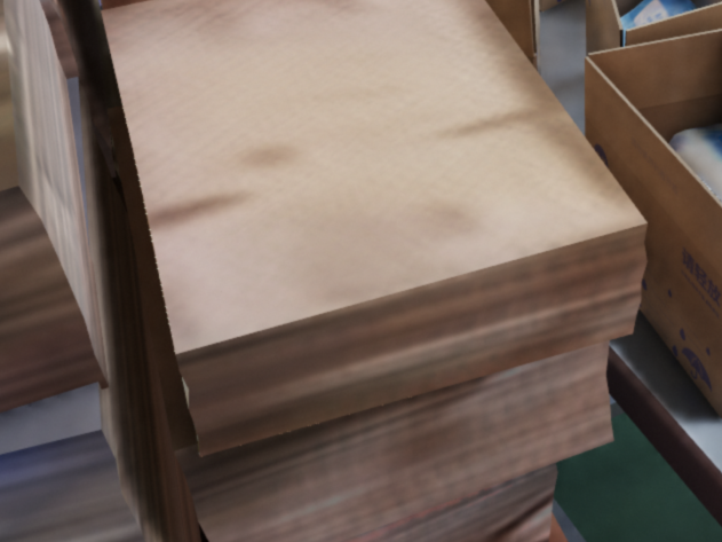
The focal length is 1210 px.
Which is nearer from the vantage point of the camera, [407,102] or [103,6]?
[407,102]

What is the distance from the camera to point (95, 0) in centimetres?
93.6

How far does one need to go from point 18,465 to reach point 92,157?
0.213 meters

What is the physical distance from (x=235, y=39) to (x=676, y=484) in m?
1.072

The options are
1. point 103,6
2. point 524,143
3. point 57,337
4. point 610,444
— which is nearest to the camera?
point 57,337

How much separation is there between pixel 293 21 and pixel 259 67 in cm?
4.2

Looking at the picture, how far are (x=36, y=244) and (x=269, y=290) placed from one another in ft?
0.312

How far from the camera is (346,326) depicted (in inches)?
19.04

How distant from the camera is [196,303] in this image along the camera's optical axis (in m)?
0.489

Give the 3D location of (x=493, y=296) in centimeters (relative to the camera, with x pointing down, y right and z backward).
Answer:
(1.0, 5.4, -49.3)

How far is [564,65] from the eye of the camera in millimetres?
963

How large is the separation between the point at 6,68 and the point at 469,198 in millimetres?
199

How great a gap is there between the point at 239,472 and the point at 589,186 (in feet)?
0.642

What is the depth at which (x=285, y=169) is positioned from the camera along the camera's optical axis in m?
0.544

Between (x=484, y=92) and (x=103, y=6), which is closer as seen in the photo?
(x=484, y=92)

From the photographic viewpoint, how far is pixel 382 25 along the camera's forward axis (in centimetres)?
61.7

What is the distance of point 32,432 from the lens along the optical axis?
48.6cm

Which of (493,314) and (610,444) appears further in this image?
(610,444)

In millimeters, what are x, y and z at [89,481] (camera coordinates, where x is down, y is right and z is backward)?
(87, -112, -500)

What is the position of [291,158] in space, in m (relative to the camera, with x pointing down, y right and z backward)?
(-0.051, -0.032, -0.549)

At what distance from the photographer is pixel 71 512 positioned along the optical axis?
50.7 centimetres

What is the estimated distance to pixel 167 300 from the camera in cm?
49.2

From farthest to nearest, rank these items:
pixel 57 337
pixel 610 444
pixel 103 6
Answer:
pixel 610 444 > pixel 103 6 > pixel 57 337
